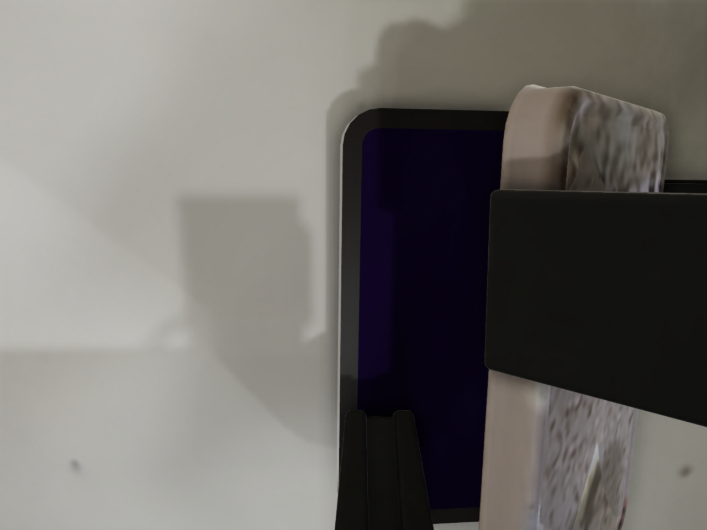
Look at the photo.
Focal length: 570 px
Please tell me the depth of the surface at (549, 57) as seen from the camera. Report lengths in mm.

131 mm

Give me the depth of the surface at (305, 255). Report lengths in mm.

138 mm

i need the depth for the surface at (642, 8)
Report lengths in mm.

130 mm

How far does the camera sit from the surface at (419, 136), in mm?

119 mm

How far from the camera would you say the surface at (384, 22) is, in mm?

130 mm

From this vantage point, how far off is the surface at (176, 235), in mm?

137 mm

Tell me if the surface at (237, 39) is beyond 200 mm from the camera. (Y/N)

N

